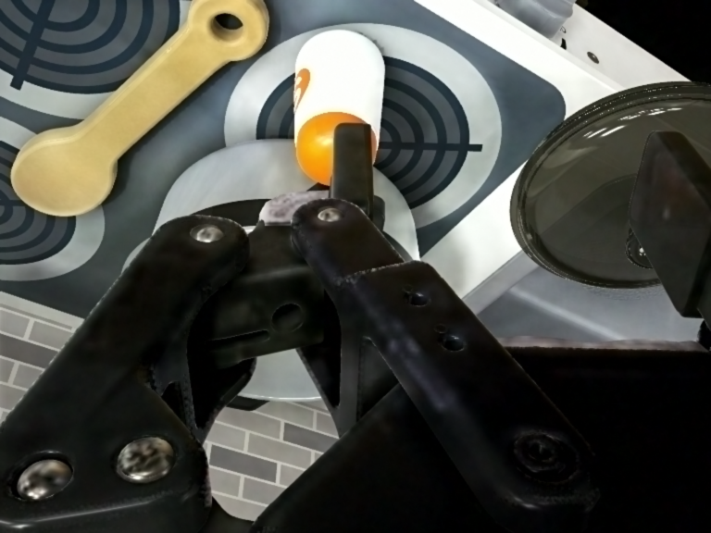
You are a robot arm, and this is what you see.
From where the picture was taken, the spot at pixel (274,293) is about 12 cm away.
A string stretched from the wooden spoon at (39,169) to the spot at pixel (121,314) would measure 26 cm.
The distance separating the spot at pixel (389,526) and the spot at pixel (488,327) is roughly 42 cm.
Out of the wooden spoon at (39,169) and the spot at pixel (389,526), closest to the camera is the spot at pixel (389,526).
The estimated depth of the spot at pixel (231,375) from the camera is 12 cm.
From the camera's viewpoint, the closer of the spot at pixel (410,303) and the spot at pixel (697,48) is the spot at pixel (410,303).
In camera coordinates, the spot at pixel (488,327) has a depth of 49 cm.
